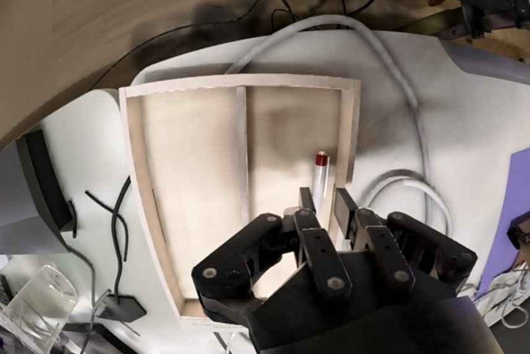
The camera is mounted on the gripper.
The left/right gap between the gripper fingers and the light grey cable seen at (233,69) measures 0.07 m left.
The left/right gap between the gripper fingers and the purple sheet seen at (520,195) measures 0.39 m right.
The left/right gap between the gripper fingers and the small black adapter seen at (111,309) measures 0.31 m left.
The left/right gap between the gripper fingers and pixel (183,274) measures 0.14 m left.
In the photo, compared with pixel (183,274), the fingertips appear higher.
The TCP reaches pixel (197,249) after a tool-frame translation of 0.12 m left, 0.07 m down and 0.03 m forward.
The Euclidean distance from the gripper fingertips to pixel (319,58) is 0.12 m.
